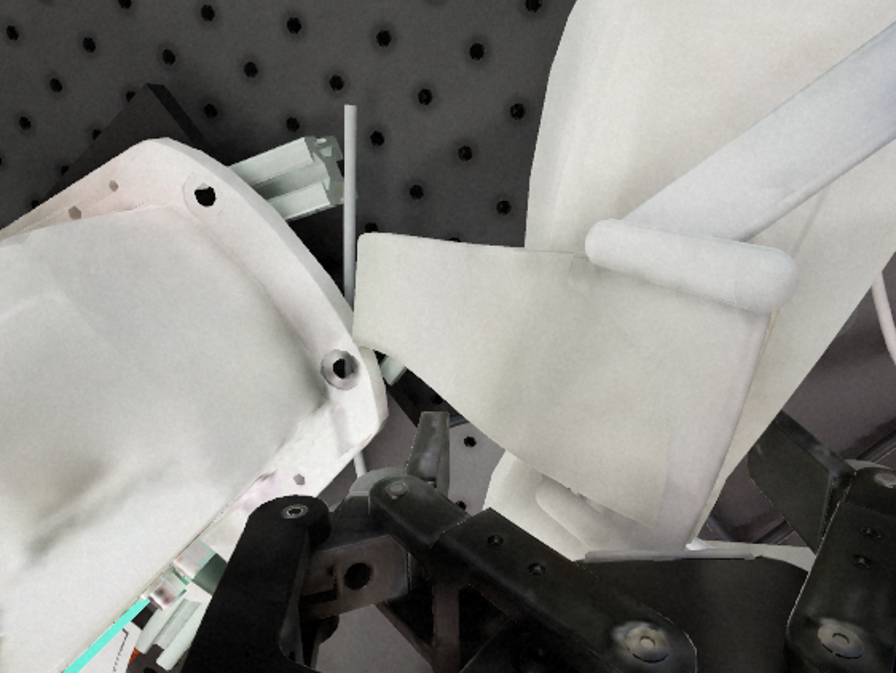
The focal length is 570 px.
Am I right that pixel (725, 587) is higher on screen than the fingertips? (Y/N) N
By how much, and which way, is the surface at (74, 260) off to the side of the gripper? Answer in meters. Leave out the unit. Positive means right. -0.153
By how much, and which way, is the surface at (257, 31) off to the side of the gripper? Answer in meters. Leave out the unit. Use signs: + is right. -0.118
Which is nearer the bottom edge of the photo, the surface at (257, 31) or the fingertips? the fingertips
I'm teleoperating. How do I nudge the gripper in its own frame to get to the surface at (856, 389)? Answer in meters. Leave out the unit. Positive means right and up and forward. (+0.122, -0.014, +0.054)
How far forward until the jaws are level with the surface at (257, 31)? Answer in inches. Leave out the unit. 3.5
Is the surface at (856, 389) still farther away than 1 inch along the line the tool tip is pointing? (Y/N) Y
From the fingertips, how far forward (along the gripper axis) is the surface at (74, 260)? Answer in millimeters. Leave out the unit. 14
